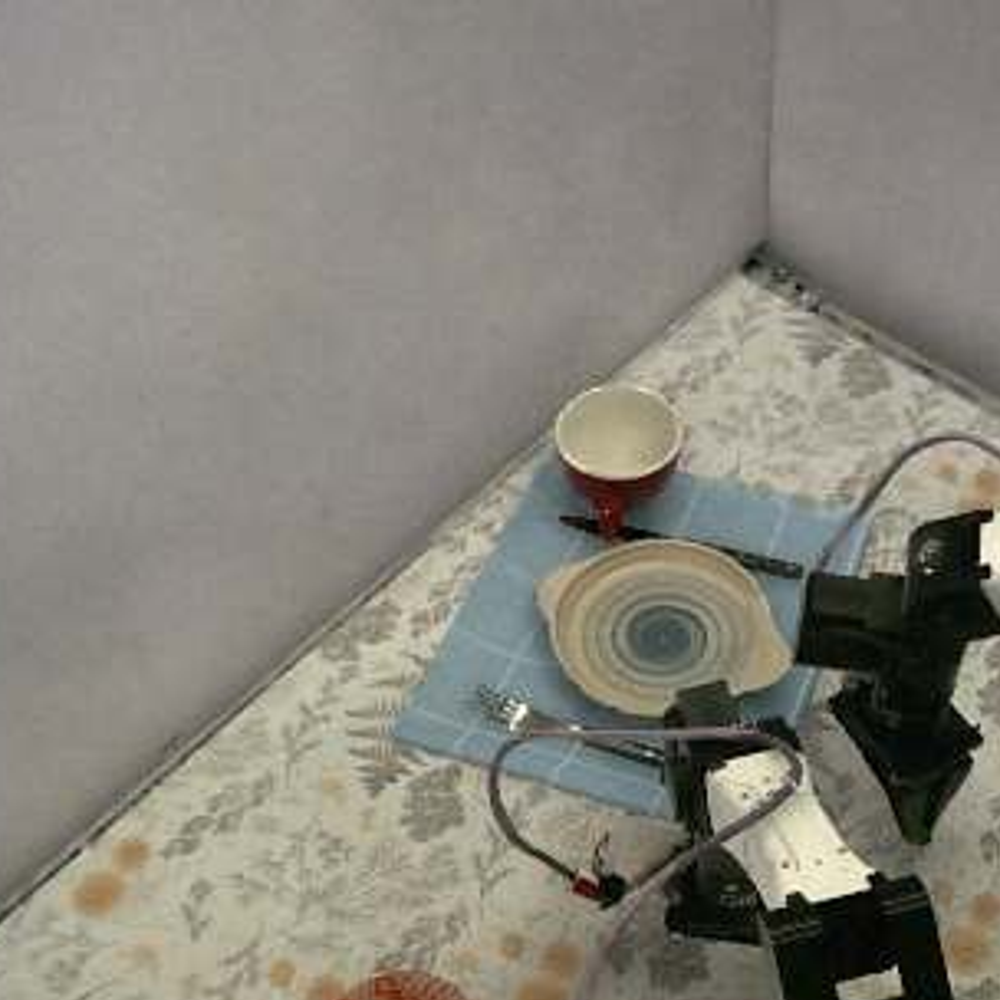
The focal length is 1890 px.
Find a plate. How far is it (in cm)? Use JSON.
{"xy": [649, 593], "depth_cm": 163.3}
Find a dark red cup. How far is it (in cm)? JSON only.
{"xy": [633, 449], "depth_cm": 172.3}
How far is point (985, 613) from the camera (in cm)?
125.6
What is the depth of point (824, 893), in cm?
102.1
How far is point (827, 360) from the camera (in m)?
1.82
